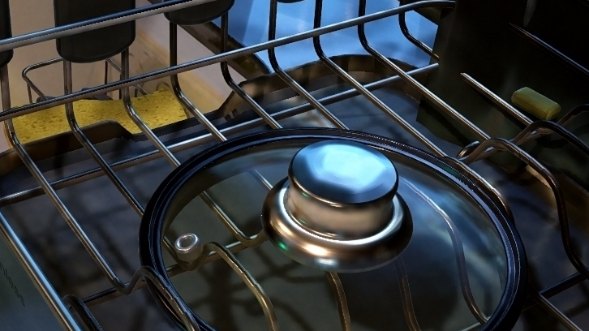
the glass pot lid at pixel x=309, y=311 depth: 0.356 meters
the wire sink caddy at pixel x=43, y=96 observed depth: 0.726 meters
farther from viewpoint the point at x=509, y=267 vs the metal dish rack at pixel x=588, y=284: the metal dish rack at pixel x=588, y=284
the point at x=327, y=84 z distance from camera: 0.614 meters
